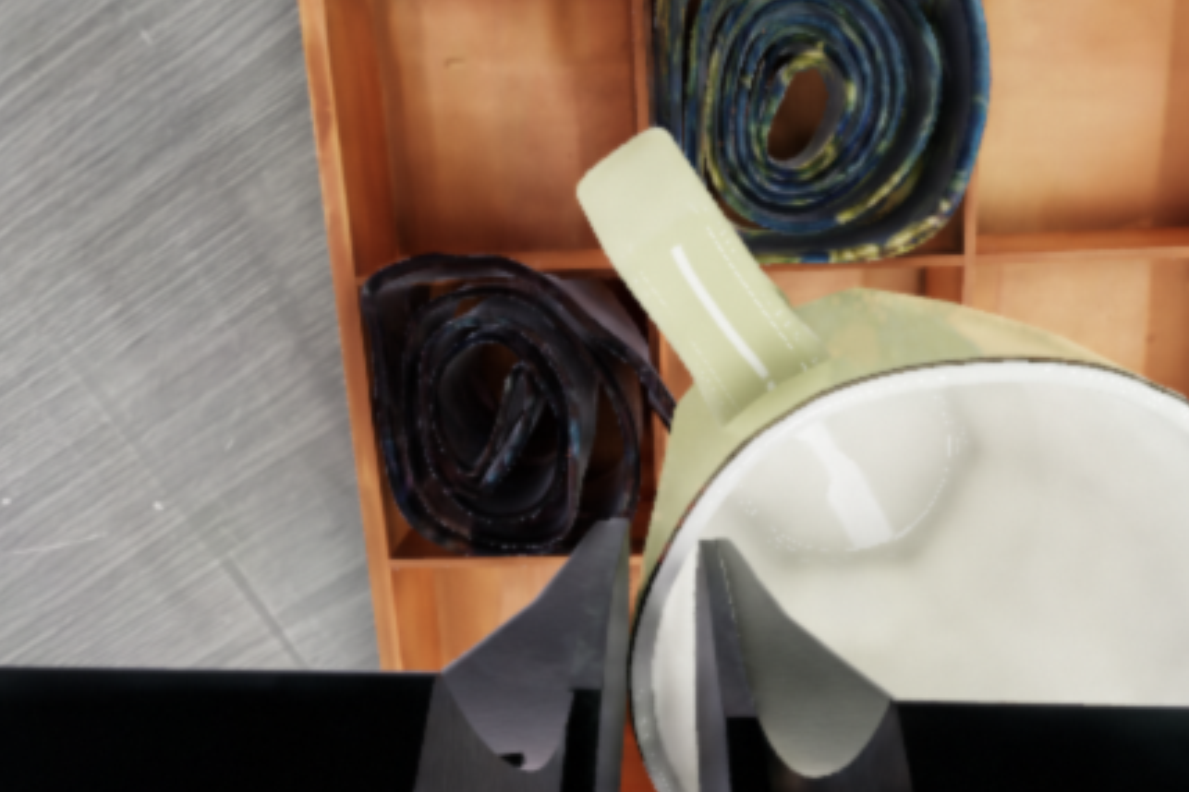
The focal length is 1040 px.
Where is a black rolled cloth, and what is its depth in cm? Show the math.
Location: (422, 383)
Endpoints: (505, 258), (546, 553)
Size in the image = √((546 − 505)² + (553 − 258)²) = 298 px
Actual size ≈ 8.6 cm
Distance from the camera = focal length × actual size / size in the image = 1040 × 8.6 / 298 = 30.0 cm
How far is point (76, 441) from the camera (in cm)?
36.5
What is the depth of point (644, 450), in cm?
34.3
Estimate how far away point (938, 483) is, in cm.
23.0
